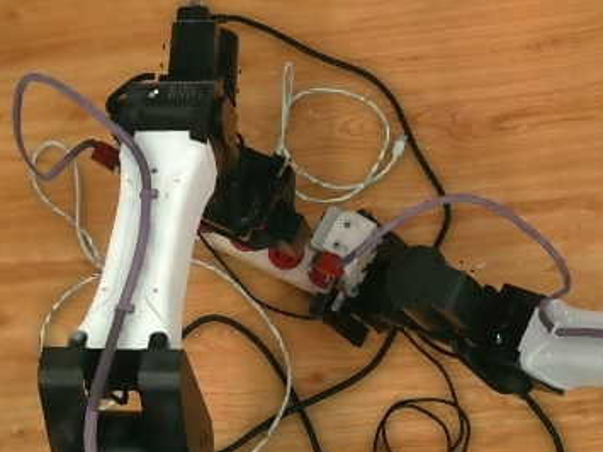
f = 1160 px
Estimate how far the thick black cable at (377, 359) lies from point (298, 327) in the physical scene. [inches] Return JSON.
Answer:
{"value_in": 3.5}
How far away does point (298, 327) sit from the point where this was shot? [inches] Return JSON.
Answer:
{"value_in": 45.9}
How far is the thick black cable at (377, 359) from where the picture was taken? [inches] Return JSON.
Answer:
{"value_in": 44.6}
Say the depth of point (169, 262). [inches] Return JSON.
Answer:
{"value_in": 29.8}
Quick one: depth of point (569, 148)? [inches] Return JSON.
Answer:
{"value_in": 46.2}
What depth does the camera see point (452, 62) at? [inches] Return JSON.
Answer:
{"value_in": 47.9}
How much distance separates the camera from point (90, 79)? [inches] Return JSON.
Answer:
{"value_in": 50.0}
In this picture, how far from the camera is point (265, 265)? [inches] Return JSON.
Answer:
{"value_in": 45.5}
